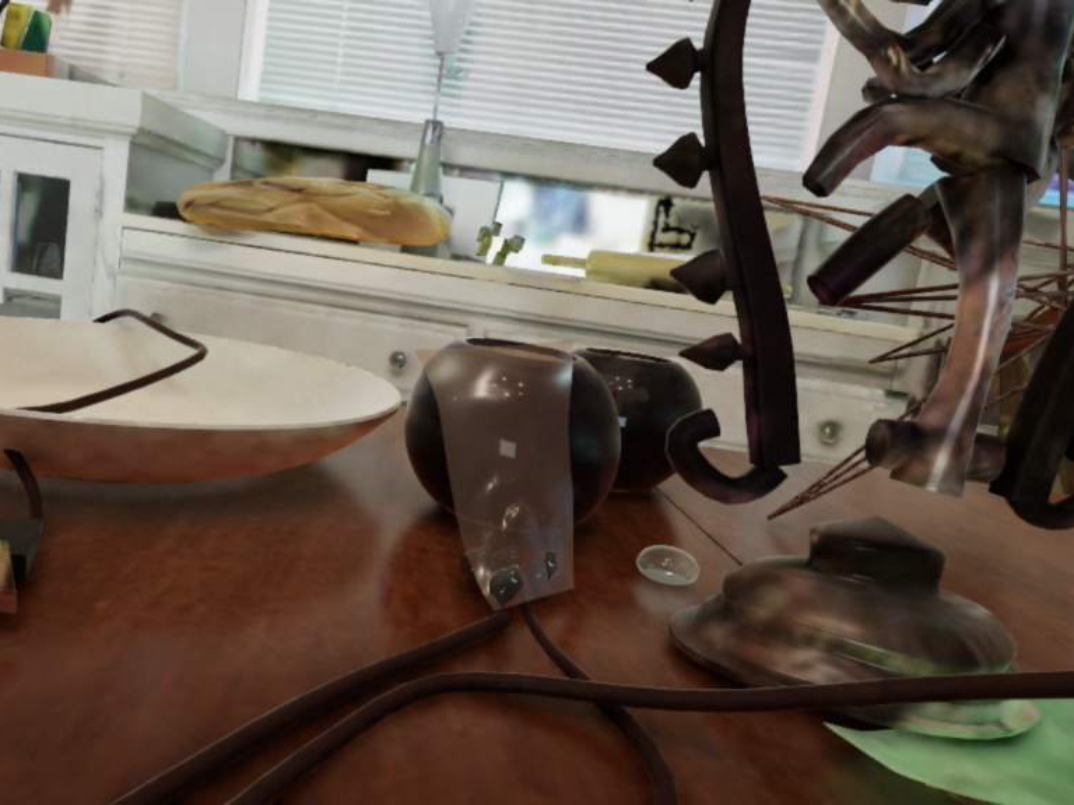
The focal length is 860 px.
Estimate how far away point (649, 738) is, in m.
0.162
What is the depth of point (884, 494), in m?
0.441
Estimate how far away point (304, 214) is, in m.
1.498
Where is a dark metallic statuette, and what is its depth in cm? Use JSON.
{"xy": [1007, 106], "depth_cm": 18.7}
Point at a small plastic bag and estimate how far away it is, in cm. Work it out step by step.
Pixel: (511, 461)
Edge pixels: (494, 346), (511, 606)
Apparent span = sqrt((511 - 494)**2 + (606 - 346)**2) = 261 px
Real span ~ 7.1 cm
Distance from the camera = focal length * real span / apparent span = 860 * 7.1 / 261 = 23.4 cm
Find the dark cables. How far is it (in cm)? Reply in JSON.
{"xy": [195, 769], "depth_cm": 13.3}
